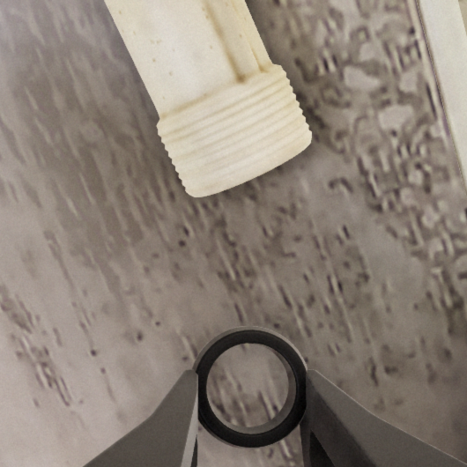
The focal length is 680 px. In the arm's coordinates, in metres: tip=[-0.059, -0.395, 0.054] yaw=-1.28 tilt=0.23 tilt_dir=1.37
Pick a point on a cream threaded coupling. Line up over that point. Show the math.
Cream threaded coupling: pixel (252, 116)
Spot straight below the gripper: (263, 335)
Error right in the picture ≈ -0.001 m
Error up in the picture ≈ 0.063 m
Picture right, in the arm's axes = (cos(yaw), sin(yaw)) = (cos(-1.28), sin(-1.28)) = (0.287, -0.958)
Picture up, in the arm's axes = (-sin(yaw), cos(yaw)) = (0.958, 0.287)
Move = error right · picture right + error up · picture up = -0.001 · (0.287, -0.958) + 0.063 · (0.958, 0.287) = (0.060, 0.019) m
Goal = tip + move = (-0.059, -0.395) + (0.060, 0.019) = (0.001, -0.376) m
Distance to move = √(0.060² + 0.019²) = 0.063 m
Lined up to begin with (within 0.02 m)? 0.063 ≥ 0.02, so no
